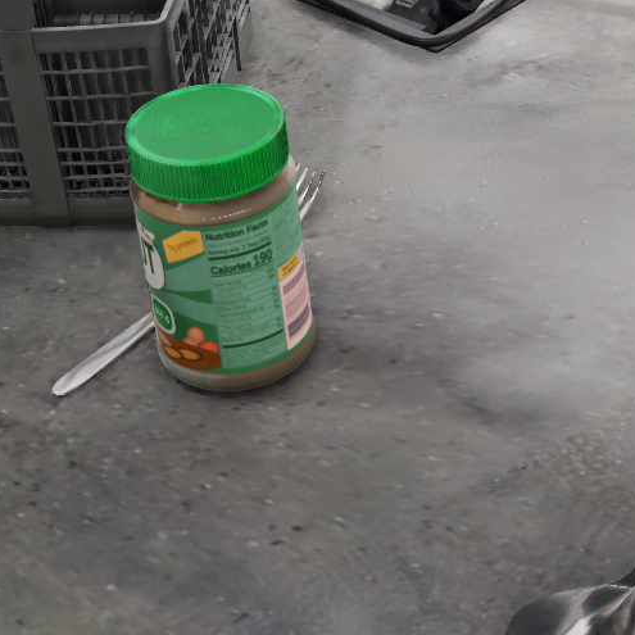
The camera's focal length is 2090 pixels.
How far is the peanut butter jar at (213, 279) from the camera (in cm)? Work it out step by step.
Actual size ≈ 7.3 cm
Edge pixels: (147, 288), (306, 267)
Size in pixels = sqrt((306 - 147)^2 + (288 - 267)^2) = 160 px
Distance from the camera = focal length * actual size / size in pixels = 2090 * 7.3 / 160 = 95.4 cm
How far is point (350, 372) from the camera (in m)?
0.982
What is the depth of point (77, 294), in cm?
104.7
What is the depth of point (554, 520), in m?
0.890
